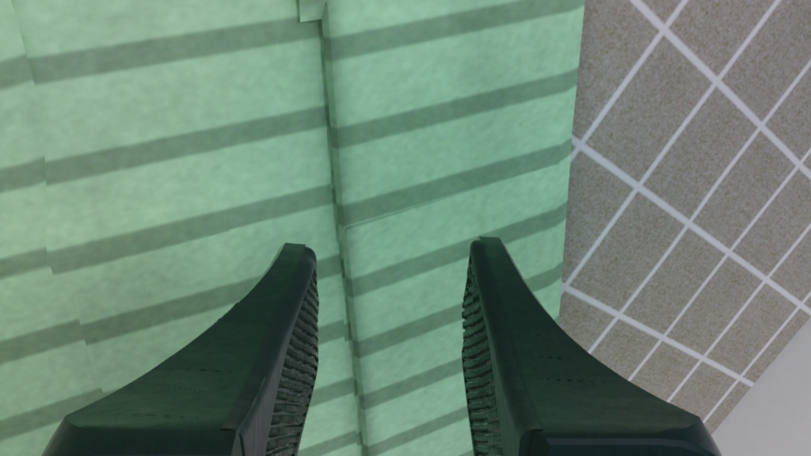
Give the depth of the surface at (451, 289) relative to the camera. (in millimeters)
283
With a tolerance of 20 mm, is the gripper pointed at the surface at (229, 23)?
No.
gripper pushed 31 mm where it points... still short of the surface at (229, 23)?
Yes.
